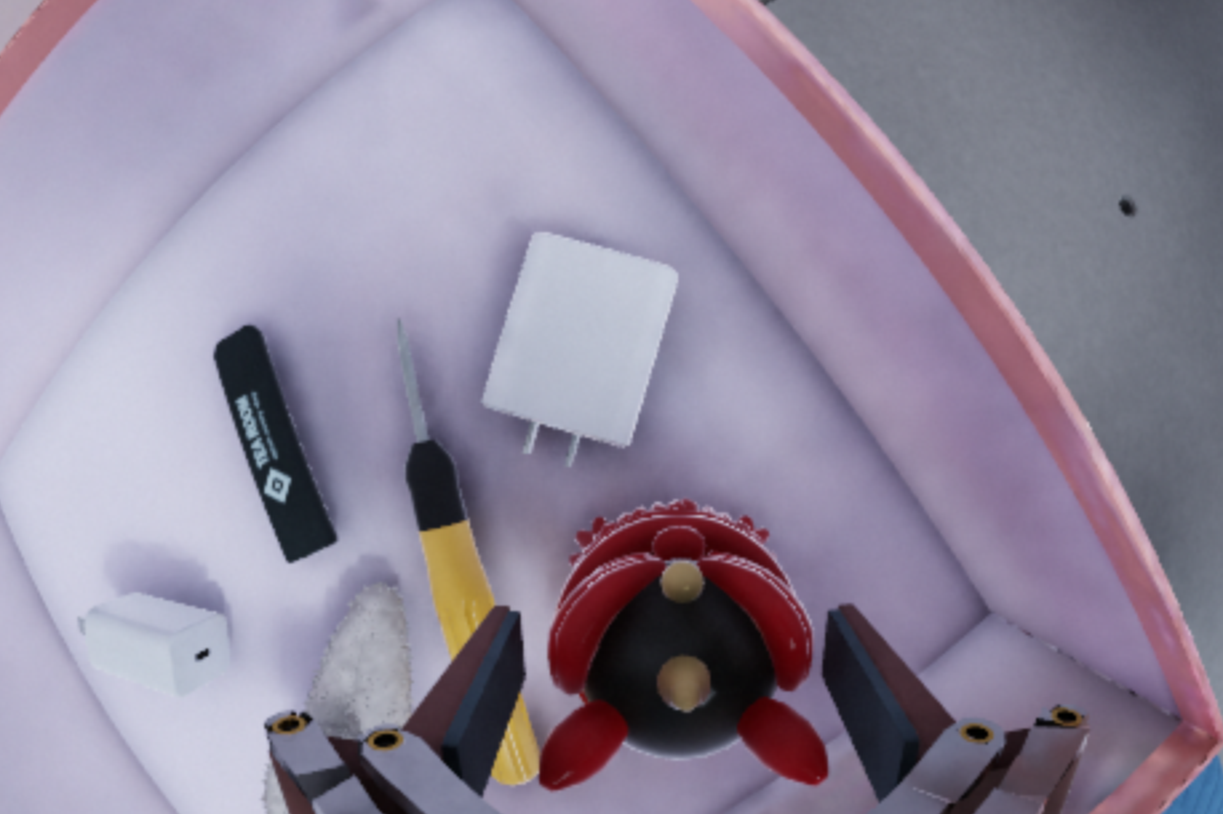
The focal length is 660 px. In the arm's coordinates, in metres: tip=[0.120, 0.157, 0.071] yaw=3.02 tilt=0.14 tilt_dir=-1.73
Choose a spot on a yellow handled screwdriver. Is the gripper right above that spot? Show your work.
Yellow handled screwdriver: at (444, 540)
Where the gripper would land: (670, 598)
Gap right in the picture ≈ -0.067 m
Gap up in the picture ≈ 0.019 m
Picture right, in the arm's axes = (cos(yaw), sin(yaw)) = (cos(3.02), sin(3.02)) = (-0.993, 0.121)
Picture up, in the arm's axes = (-sin(yaw), cos(yaw)) = (-0.121, -0.993)
Move = gap right × picture right + gap up × picture up = -0.067 × (-0.993, 0.121) + 0.019 × (-0.121, -0.993) = (0.064, -0.027) m
Target = tip + move = (0.120, 0.157) + (0.064, -0.027) = (0.184, 0.130) m
Distance to move = √(0.064² + (-0.027)²) = 0.069 m
Lined up (within 0.02 m)? 0.069 ≥ 0.02, so no
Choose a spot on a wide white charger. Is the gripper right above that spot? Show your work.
Wide white charger: at (578, 372)
Where the gripper would land: (670, 598)
Gap right in the picture ≈ -0.026 m
Gap up in the picture ≈ 0.067 m
Picture right, in the arm's axes = (cos(yaw), sin(yaw)) = (cos(3.02), sin(3.02)) = (-0.993, 0.121)
Picture up, in the arm's axes = (-sin(yaw), cos(yaw)) = (-0.121, -0.993)
Move = gap right × picture right + gap up × picture up = -0.026 × (-0.993, 0.121) + 0.067 × (-0.121, -0.993) = (0.018, -0.070) m
Target = tip + move = (0.120, 0.157) + (0.018, -0.070) = (0.138, 0.087) m
Distance to move = √(0.018² + (-0.070)²) = 0.072 m
Lined up (within 0.02 m)? 0.072 ≥ 0.02, so no
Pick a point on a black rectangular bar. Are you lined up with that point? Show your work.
Black rectangular bar: at (265, 398)
Where the gripper would land: (670, 598)
Gap right in the picture ≈ -0.132 m
Gap up in the picture ≈ 0.061 m
Picture right, in the arm's axes = (cos(yaw), sin(yaw)) = (cos(3.02), sin(3.02)) = (-0.993, 0.121)
Picture up, in the arm's axes = (-sin(yaw), cos(yaw)) = (-0.121, -0.993)
Move = gap right × picture right + gap up × picture up = -0.132 × (-0.993, 0.121) + 0.061 × (-0.121, -0.993) = (0.124, -0.077) m
Target = tip + move = (0.120, 0.157) + (0.124, -0.077) = (0.244, 0.080) m
Distance to move = √(0.124² + (-0.077)²) = 0.146 m
Lined up (within 0.02 m)? 0.146 ≥ 0.02, so no
